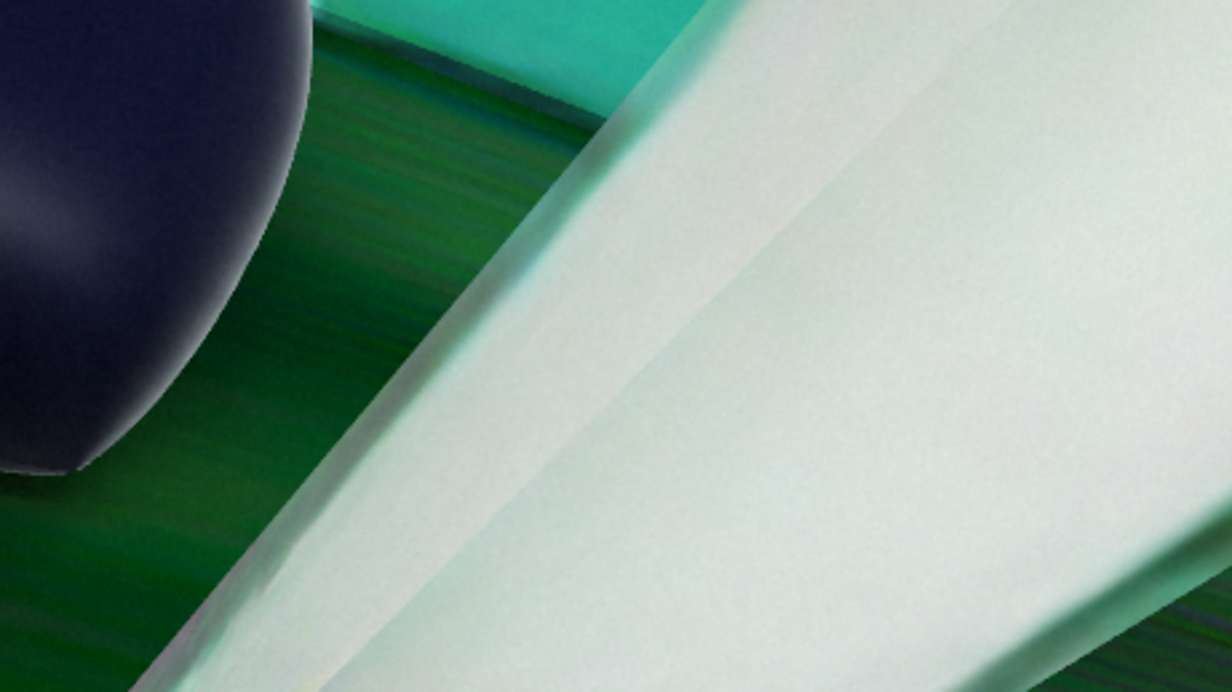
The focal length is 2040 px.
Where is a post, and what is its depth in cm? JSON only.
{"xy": [725, 396], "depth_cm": 18.1}
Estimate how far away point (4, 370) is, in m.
0.45
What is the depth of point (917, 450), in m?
0.18
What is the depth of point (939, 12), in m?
0.15
